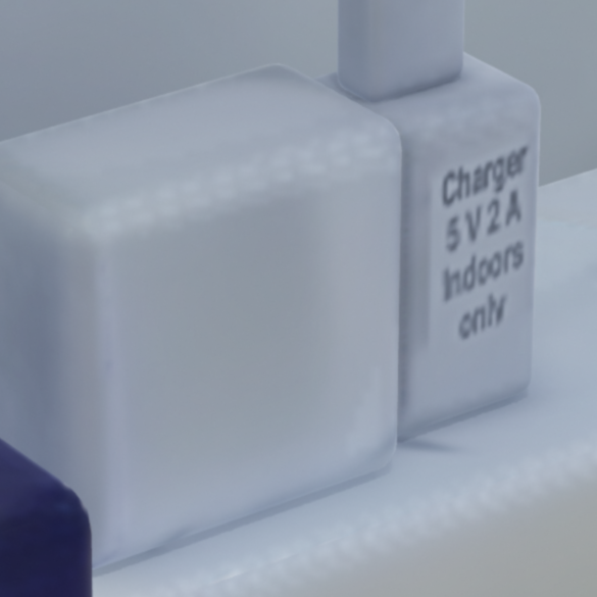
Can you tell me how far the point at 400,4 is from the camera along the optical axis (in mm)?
547

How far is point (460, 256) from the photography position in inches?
21.94

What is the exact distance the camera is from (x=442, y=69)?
55.5 cm

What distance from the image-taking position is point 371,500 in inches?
21.69

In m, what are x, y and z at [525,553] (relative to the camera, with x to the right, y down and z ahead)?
(0.027, 0.031, 0.563)

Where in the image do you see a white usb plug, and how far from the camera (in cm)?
(404, 48), 55.0 cm

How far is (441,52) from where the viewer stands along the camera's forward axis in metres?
0.553

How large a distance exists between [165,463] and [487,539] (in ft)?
0.155

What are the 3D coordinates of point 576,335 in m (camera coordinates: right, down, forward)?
(0.035, 0.005, 0.590)

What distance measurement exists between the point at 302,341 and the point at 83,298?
33 millimetres

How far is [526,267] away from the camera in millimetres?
565

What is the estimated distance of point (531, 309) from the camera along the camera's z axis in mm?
568

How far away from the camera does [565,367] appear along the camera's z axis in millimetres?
582

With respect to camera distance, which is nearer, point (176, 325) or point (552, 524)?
point (176, 325)

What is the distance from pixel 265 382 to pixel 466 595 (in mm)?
42

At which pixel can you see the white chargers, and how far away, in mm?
(213, 354), 530 mm
